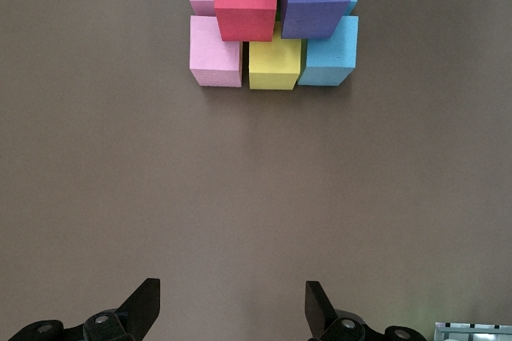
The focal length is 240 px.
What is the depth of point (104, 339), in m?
0.09
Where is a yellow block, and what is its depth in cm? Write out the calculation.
Location: (264, 68)
Edge pixels: (249, 54), (300, 56)
Apparent span = sqrt((300 - 249)^2 + (56 - 54)^2) = 51 px
Real span ≈ 6.2 cm
Depth = focal length * real span / apparent span = 240 * 6.2 / 51 = 29.2 cm
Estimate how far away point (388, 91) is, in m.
0.35
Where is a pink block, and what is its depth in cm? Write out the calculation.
Location: (225, 61)
Edge pixels: (190, 50), (242, 51)
Apparent span = sqrt((242 - 190)^2 + (51 - 50)^2) = 52 px
Real span ≈ 6.6 cm
Depth = focal length * real span / apparent span = 240 * 6.6 / 52 = 30.5 cm
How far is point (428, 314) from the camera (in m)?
0.39
